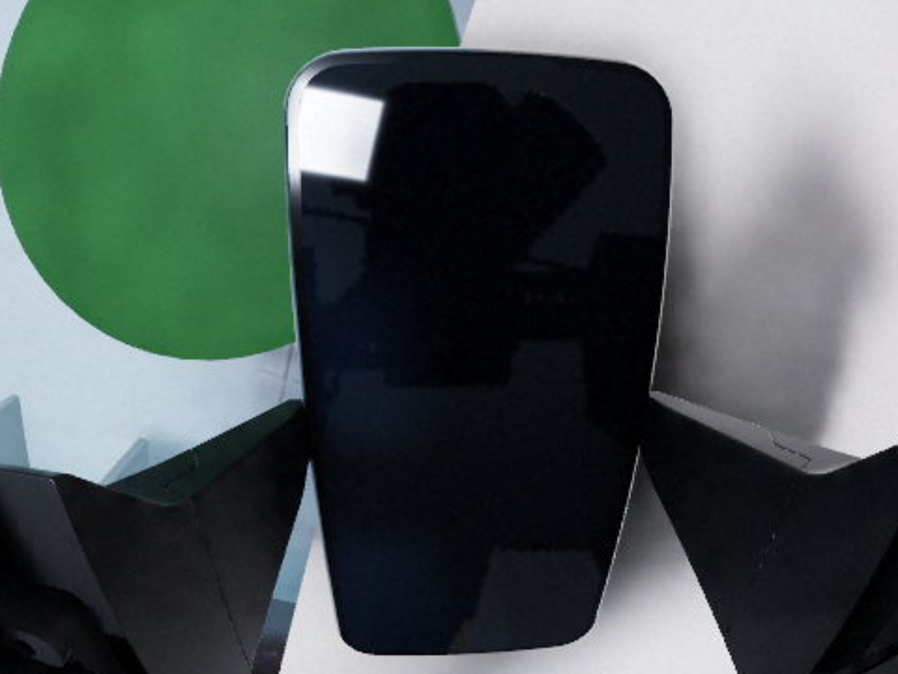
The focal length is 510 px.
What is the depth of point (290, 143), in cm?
8.5
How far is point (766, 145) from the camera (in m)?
0.096
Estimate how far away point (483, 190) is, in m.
0.088
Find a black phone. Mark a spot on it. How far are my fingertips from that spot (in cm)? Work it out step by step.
Where the fingertips would meet: pixel (469, 421), depth: about 11.1 cm
Black phone: pixel (444, 394), depth: about 10.0 cm
Ahead = object depth - fingertip depth = 10.0 - 11.1 = -1.1 cm
Right of the fingertips: about -0.6 cm
Down from the fingertips: about -0.8 cm
Distance = sqrt(ahead^2 + right^2 + down^2) = sqrt((-1.1)^2 + (-0.6)^2 + (-0.8)^2) = 1.5 cm
